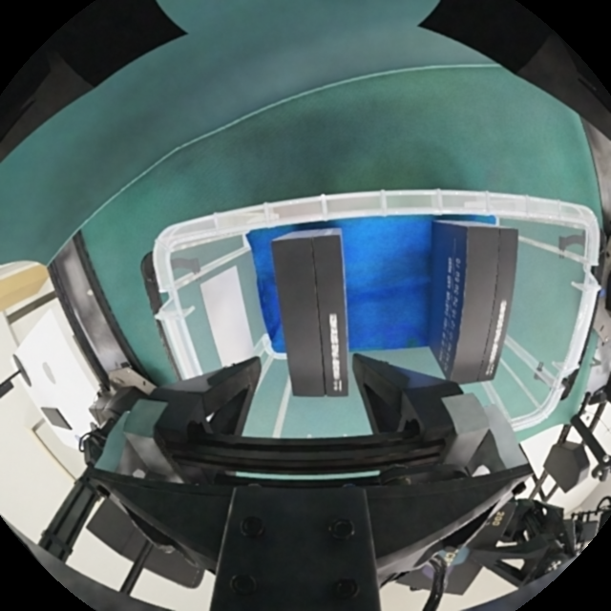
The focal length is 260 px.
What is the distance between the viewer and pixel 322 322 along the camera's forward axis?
0.649 feet

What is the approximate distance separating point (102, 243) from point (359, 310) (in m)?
0.425

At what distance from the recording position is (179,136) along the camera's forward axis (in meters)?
0.241

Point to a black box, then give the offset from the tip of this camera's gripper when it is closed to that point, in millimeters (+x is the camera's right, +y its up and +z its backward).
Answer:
(466, 305), offset (125, 35, -18)

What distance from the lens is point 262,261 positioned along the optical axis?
10.89 inches

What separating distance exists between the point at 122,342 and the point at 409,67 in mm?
594

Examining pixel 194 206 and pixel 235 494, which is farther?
pixel 194 206

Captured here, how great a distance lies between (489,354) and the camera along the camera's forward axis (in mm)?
185

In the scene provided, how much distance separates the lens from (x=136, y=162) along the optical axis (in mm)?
252

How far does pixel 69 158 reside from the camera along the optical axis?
17.4 cm

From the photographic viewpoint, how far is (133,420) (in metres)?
0.069

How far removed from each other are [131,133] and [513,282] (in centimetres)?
42.3

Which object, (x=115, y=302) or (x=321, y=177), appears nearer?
(x=321, y=177)

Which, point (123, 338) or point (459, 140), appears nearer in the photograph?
point (459, 140)

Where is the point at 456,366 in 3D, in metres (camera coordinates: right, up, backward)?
(0.134, -0.054, -0.194)

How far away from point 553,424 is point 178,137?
2.796 feet

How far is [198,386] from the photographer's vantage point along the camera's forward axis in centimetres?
9.5

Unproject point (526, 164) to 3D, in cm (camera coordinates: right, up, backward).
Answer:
(27.8, 17.7, -20.0)
